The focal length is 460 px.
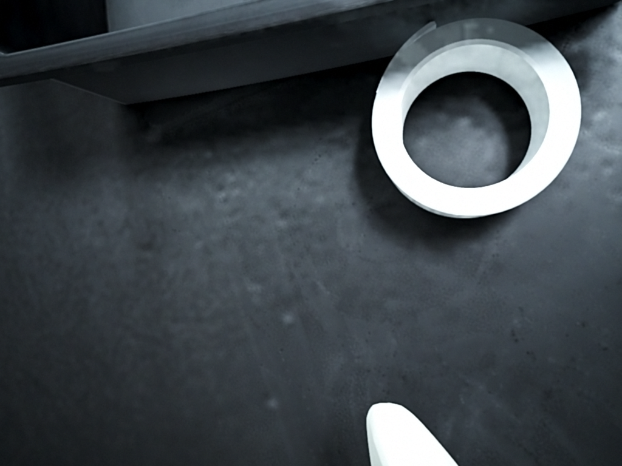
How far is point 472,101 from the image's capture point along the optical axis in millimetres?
129

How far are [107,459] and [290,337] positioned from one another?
0.259 feet

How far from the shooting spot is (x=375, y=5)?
0.09 meters

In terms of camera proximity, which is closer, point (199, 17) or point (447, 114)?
point (199, 17)

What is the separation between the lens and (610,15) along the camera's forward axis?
120 millimetres

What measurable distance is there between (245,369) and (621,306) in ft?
0.35

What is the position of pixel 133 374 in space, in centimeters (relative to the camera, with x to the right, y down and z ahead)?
(-6.0, 4.8, 15.5)

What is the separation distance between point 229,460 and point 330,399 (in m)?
0.04

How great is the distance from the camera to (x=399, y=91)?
4.50 inches

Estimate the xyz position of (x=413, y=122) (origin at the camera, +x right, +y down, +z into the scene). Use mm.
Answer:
(29, -32, 132)

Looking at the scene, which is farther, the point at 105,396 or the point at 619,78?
the point at 105,396

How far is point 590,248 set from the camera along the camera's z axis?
12.2 cm

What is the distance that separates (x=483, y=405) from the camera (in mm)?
129

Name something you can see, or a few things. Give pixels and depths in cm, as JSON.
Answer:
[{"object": "white tape roll", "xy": [546, 71], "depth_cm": 10.6}]

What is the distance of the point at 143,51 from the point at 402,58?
0.199 feet

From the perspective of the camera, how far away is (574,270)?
12.3cm

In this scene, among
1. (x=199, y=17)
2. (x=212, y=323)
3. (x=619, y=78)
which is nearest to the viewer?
(x=199, y=17)

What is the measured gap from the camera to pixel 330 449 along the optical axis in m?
0.14
